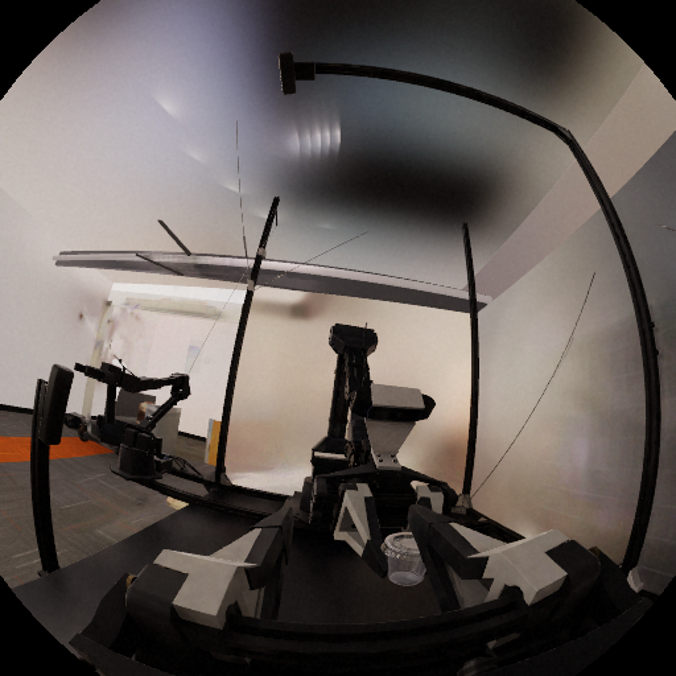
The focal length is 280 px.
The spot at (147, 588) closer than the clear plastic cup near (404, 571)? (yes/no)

Yes.

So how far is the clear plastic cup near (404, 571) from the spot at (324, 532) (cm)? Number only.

45.6

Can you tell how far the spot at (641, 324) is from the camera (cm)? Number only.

23.8

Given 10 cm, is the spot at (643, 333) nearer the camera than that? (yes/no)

No.

